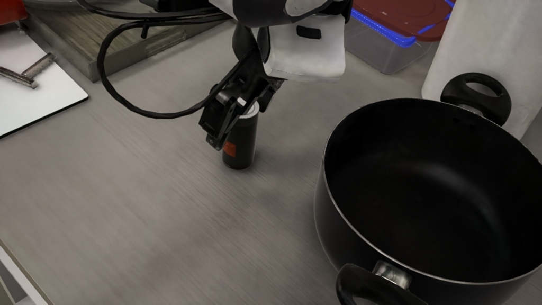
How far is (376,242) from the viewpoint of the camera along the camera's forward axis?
0.585 m

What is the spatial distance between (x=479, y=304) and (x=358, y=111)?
23.7 cm

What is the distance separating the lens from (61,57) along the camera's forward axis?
0.759 meters

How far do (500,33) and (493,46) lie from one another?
0.064 ft

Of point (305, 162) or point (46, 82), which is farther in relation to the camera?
point (46, 82)

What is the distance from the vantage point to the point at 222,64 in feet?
2.575

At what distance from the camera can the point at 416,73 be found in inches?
32.15

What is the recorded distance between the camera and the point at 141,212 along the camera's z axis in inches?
23.01

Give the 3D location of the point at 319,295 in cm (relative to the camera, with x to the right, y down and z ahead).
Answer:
(5.0, 14.9, 53.5)

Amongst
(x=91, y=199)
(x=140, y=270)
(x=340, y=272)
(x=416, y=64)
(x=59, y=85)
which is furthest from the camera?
(x=416, y=64)

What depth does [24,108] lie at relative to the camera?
0.670 metres

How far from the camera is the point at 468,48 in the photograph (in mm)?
656

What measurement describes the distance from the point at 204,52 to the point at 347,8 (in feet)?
1.373

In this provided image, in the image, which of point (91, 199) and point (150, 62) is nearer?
point (91, 199)

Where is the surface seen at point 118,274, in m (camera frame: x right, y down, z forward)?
(-0.157, 0.125, 0.529)

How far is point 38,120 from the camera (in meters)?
0.663

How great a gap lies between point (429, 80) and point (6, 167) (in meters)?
0.575
